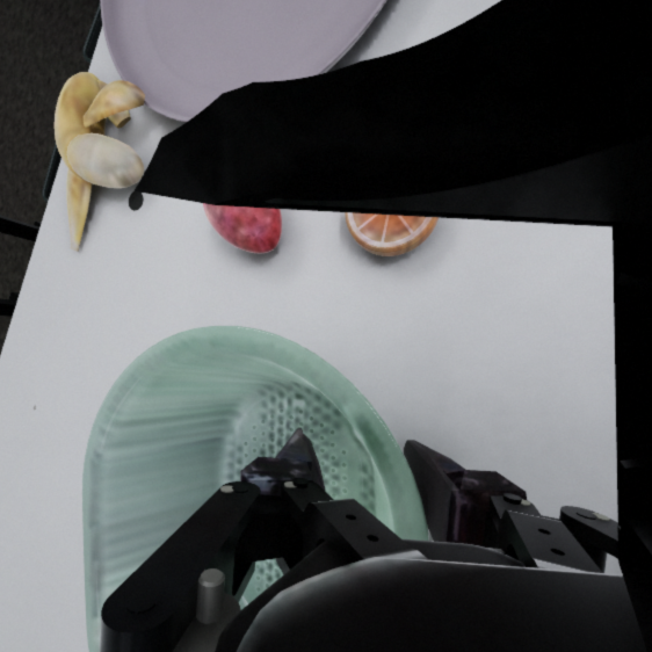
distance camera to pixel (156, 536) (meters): 0.21
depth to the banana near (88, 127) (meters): 0.29
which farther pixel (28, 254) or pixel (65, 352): pixel (28, 254)
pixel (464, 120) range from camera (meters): 0.02
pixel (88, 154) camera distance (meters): 0.27
